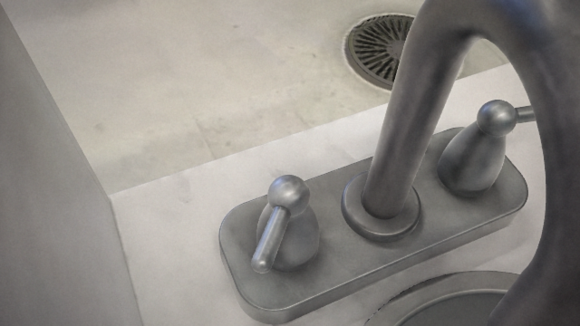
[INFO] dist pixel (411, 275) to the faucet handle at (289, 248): 71 mm
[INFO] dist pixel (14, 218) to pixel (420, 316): 185 mm
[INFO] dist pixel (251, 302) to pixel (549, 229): 139 mm
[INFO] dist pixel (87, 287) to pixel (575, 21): 135 mm
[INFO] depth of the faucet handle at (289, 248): 199 mm
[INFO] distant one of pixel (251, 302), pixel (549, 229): Pixel (251, 302)
